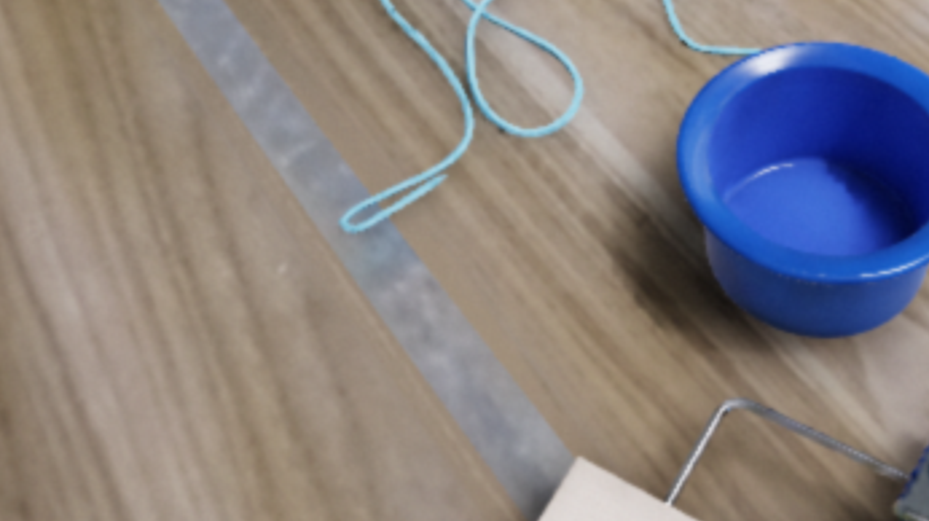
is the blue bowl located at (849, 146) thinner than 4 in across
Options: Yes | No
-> Yes
